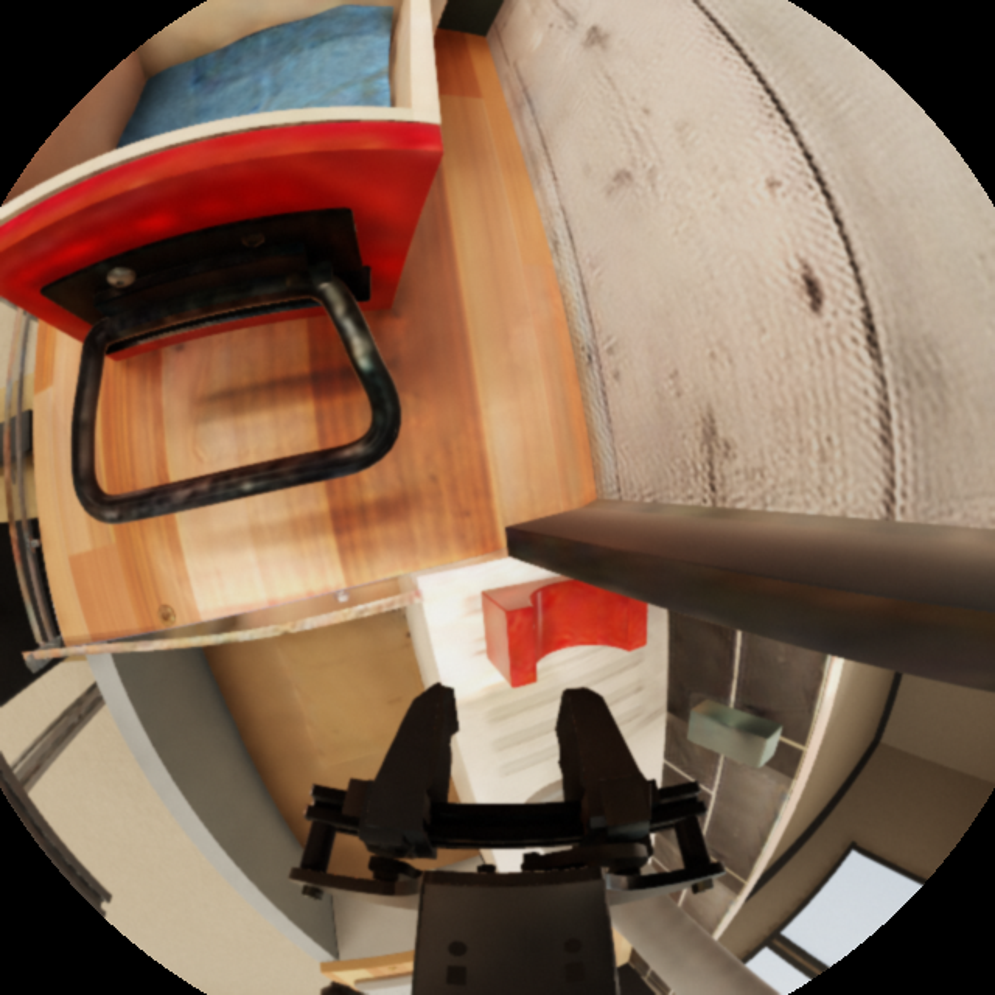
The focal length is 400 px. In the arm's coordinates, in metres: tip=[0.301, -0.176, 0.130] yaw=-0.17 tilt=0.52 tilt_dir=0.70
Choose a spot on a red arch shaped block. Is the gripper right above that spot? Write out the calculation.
Red arch shaped block: pixel (530, 631)
Spot straight below the gripper: (467, 651)
Gap right in the picture: about 0.014 m
Gap up in the picture: about 0.017 m
Picture right, in the arm's axes = (cos(yaw), sin(yaw)) = (cos(-0.17), sin(-0.17)) = (0.986, -0.169)
Picture up, in the arm's axes = (-sin(yaw), cos(yaw)) = (0.169, 0.986)
Move = gap right * picture right + gap up * picture up = 0.014 * (0.986, -0.169) + 0.017 * (0.169, 0.986) = (0.017, 0.014) m
Target = tip + move = (0.301, -0.176) + (0.017, 0.014) = (0.318, -0.162) m
Distance to move = sqrt(0.017^2 + 0.014^2) = 0.022 m
Lined up (within 0.02 m)? 0.022 >= 0.02, so no
